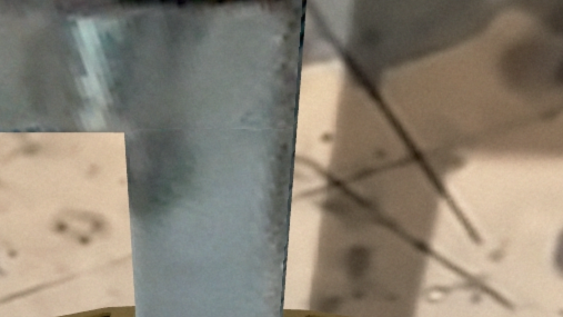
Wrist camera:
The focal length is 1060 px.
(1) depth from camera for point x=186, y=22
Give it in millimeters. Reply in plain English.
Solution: Point x=186, y=22 appears at a camera distance of 120 millimetres.
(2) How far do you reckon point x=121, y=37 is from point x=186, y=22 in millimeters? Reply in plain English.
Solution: distance from point x=121, y=37 to point x=186, y=22 is roughly 8 millimetres
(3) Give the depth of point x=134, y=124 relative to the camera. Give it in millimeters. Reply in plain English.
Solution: From the viewpoint of this photo, point x=134, y=124 is 130 millimetres away.
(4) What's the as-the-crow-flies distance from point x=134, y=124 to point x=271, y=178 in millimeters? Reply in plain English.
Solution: The vector from point x=134, y=124 to point x=271, y=178 has a length of 19 millimetres.
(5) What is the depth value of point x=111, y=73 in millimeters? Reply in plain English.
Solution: Along the camera's viewing axis, point x=111, y=73 is 125 millimetres out.
